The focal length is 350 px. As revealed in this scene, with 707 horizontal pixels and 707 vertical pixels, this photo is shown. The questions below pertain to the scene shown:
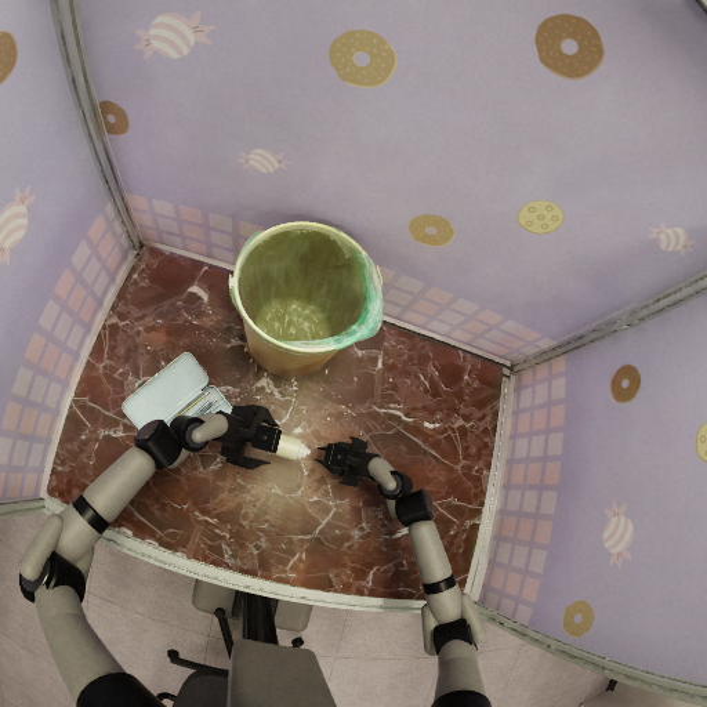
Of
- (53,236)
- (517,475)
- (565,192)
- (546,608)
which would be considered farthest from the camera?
(517,475)

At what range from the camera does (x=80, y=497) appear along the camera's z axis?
13.96 inches

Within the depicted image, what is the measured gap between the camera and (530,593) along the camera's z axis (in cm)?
64.2

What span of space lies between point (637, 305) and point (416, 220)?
0.538m

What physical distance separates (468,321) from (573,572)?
687 millimetres

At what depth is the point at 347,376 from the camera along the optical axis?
852 millimetres

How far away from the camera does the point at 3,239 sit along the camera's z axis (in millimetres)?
341

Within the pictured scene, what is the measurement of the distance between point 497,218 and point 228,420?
0.586 metres

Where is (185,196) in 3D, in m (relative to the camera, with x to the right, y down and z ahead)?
(-0.365, -0.341, 0.644)

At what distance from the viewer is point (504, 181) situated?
0.462 meters

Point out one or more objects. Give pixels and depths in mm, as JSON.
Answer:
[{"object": "beige trash bin", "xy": [276, 289], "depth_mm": 790}, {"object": "light blue pencil case", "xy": [182, 390], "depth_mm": 705}]

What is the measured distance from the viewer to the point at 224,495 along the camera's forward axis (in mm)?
691

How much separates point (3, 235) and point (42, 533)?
18.26 inches

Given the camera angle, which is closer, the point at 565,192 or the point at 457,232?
the point at 565,192

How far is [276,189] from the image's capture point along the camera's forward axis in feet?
1.955

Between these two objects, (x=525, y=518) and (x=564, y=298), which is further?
(x=525, y=518)

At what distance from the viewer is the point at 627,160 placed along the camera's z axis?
1.100 ft

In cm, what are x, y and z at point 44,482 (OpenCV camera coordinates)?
(-77.0, 32.2, 58.3)
